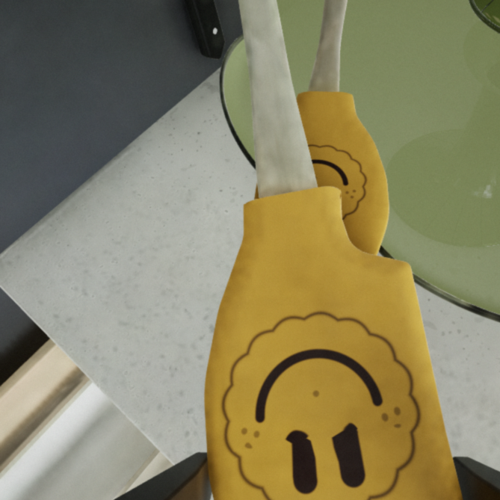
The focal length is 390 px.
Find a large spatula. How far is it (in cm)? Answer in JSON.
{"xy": [383, 476], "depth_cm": 9.1}
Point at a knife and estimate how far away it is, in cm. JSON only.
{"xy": [210, 46], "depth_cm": 32.9}
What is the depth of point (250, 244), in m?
0.11
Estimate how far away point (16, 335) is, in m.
0.36
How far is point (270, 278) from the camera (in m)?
0.11
